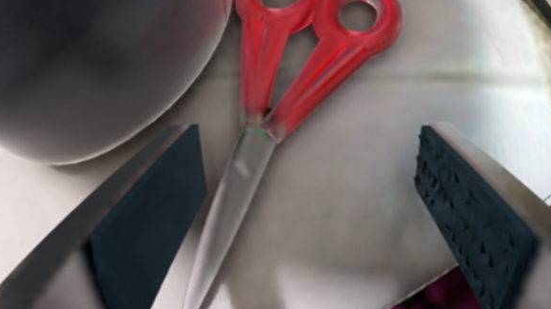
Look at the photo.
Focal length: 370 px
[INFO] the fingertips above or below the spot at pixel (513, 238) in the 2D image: above
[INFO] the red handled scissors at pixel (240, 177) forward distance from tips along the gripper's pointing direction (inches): 0.4
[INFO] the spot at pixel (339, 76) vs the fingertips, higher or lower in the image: higher
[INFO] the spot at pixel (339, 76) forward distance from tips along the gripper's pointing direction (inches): 1.1
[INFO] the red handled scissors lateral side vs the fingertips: left
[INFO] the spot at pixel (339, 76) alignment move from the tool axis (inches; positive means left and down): -0.4, -0.7
